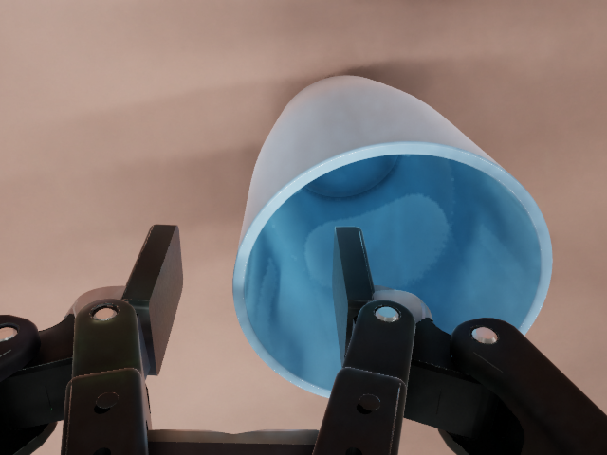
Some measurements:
Not the pixel distance, the real one: how far is the point at <562, 266> from the point at <198, 123>? No need to be exact.
0.18 m

What is the depth value of the point at <359, 247>? No need to be exact.
0.14 m

I need to know: is the point at <562, 266> nearer the camera than the point at <263, 264> is? (Y/N)
N

depth of the point at <198, 123>
No need to be exact.
0.22 m

Tell me the distance between the camera and the point at <507, 451>. No need to be exact.
0.11 m

What distance is the point at <512, 408> from the camera at? No need to be exact.
0.10 m

Along the viewing direction, how far away is the point at <208, 234>? No need to be exact.
0.25 m

